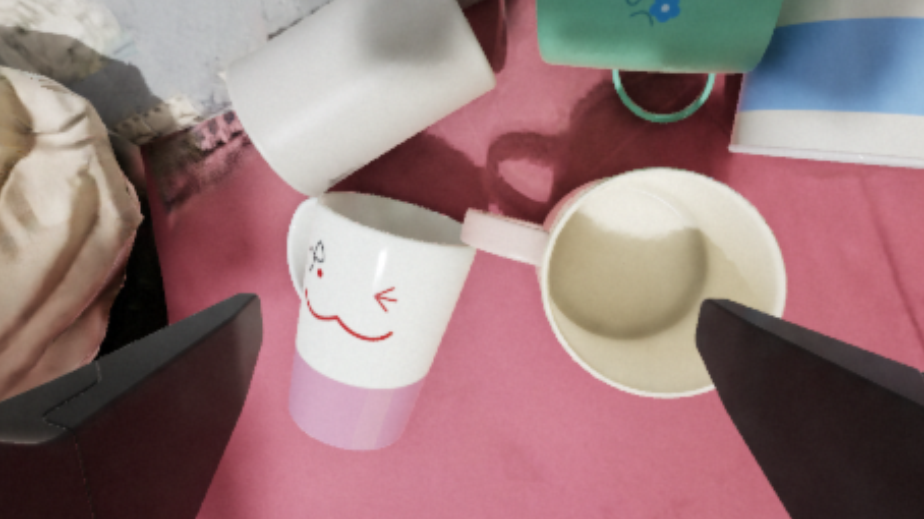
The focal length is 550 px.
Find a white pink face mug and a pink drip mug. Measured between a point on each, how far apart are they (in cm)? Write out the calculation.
White pink face mug: pixel (389, 253), depth ≈ 23.0 cm
Pink drip mug: pixel (605, 255), depth ≈ 28.2 cm
Gap in the image plane ≈ 10.8 cm
Depth gap = 28.2 − 23.0 = 5.2 cm
Distance = √(gap in the image plane² + depth gap²) = √(10.8² + 5.2²) = 12.0 cm
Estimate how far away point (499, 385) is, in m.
0.303
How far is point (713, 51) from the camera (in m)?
0.219
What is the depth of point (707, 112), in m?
0.282
